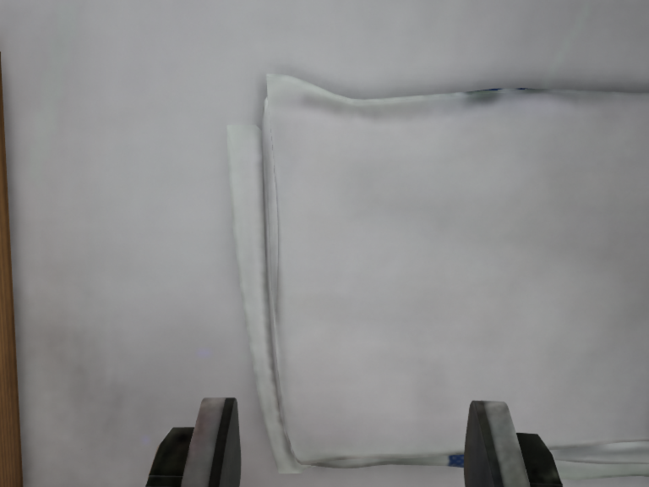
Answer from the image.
Q: In terms of distance from the camera, does pixel <79, 246> exceed pixel <154, 462>?
A: yes
Q: farther from camera: pixel <569, 378> or pixel <152, 13>?
A: pixel <569, 378>
Q: Estimate depth: pixel <346, 342>. (Unit: centimetres) No need to be exact.
A: 25 cm
